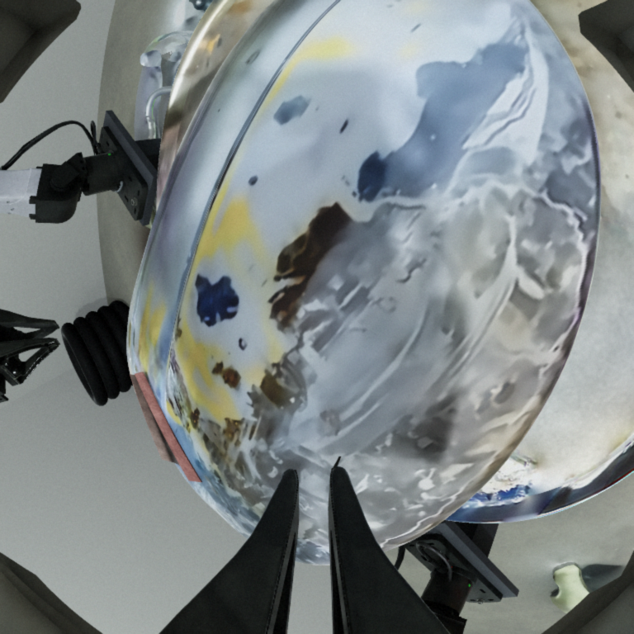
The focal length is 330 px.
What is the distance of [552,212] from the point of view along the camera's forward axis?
97mm

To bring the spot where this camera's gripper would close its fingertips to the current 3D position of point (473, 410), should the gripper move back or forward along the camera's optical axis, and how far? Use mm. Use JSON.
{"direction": "forward", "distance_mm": 19}

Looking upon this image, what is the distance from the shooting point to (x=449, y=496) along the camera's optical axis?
127 mm

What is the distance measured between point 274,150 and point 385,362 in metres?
0.112

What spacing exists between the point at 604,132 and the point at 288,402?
23.8 centimetres

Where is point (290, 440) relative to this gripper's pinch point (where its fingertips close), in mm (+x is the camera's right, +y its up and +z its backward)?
(-12, -8, -54)

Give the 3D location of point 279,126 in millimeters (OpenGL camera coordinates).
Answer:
(-19, 96, -143)

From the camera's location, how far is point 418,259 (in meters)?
0.115

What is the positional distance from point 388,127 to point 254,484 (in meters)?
0.196

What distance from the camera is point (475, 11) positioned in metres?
0.102

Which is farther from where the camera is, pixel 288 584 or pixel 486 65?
pixel 486 65

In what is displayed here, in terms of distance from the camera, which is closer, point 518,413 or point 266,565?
point 266,565

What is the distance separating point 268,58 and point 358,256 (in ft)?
0.508

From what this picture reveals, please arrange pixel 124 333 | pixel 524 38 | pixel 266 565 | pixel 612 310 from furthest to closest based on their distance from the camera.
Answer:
pixel 124 333 > pixel 612 310 > pixel 524 38 > pixel 266 565

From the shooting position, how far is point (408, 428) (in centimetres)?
12.4

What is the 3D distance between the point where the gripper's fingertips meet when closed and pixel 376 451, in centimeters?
4.5

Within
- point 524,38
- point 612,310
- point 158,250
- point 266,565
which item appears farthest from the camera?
point 158,250

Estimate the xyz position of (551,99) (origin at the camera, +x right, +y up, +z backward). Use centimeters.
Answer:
(10.3, 9.6, -9.4)

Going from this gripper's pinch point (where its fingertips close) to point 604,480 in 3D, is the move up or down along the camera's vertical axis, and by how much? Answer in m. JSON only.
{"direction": "down", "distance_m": 0.080}

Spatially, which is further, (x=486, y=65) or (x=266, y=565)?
(x=486, y=65)

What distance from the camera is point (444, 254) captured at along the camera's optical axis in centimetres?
11.1

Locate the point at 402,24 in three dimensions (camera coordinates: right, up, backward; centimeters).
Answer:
(4.4, 15.1, -11.5)

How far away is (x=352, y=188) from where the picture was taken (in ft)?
0.408

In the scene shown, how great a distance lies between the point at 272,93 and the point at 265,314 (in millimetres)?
121

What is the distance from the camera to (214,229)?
16.6cm

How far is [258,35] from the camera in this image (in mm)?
179

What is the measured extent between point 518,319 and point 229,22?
0.380 m
